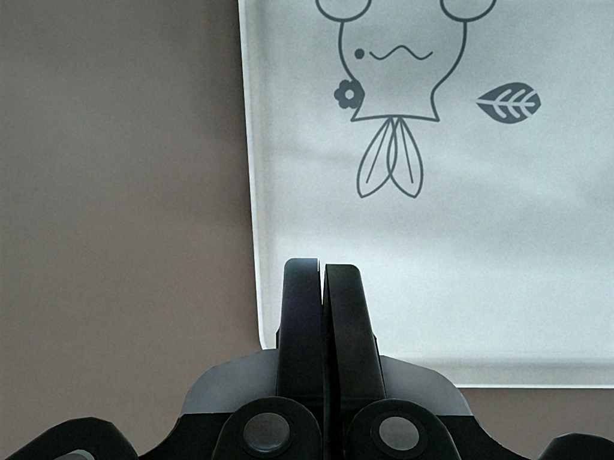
Please report the distance between the lens and the spot at pixel (276, 277). In meters, please. Answer: 0.21 meters.
Which of the spot at pixel (605, 24) and the spot at pixel (416, 361) is the camera farther from? Answer: The spot at pixel (416, 361).
distance camera the spot at pixel (257, 117)
In meters, please. Answer: 0.17 meters.
which one closer to camera, the spot at pixel (183, 238) or the spot at pixel (308, 266)? Answer: The spot at pixel (308, 266).
Estimate depth: the spot at pixel (274, 291). In meters, please. Answer: 0.22 meters.
